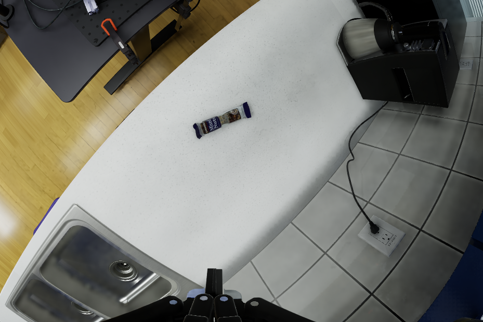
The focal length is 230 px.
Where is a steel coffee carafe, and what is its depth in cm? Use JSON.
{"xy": [357, 39], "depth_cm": 59.3}
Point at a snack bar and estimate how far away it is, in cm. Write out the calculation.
Location: (215, 121)
Endpoints: (195, 131), (249, 108)
Size in pixels = √((249 - 195)² + (131 - 108)²) = 59 px
True size ≈ 15.9 cm
Distance from the camera = focal length × true size / size in pixels = 230 × 15.9 / 59 = 62.0 cm
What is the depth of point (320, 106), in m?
0.686
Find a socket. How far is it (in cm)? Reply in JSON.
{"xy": [391, 235], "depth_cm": 42.9}
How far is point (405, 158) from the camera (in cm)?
54.9
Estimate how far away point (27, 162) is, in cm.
117.1
